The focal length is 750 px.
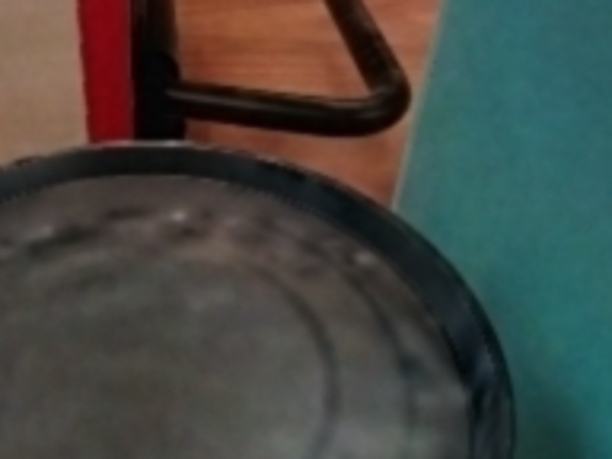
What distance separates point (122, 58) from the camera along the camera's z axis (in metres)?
0.147

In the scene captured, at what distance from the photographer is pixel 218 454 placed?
2.51 inches

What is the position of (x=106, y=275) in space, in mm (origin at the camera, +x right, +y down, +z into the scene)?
(-21, 5, 78)

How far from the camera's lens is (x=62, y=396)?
0.065 metres

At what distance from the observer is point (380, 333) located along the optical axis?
0.077 metres

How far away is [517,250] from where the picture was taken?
91 mm

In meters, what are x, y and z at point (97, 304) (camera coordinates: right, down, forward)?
(-0.022, 0.008, 0.075)

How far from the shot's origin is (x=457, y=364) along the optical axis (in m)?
0.075

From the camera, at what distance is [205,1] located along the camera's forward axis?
1.032 ft

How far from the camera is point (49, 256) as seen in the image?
8.0 centimetres

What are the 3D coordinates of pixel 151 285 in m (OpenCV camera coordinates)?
(-0.016, 0.006, 0.078)

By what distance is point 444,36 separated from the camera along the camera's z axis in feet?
0.369
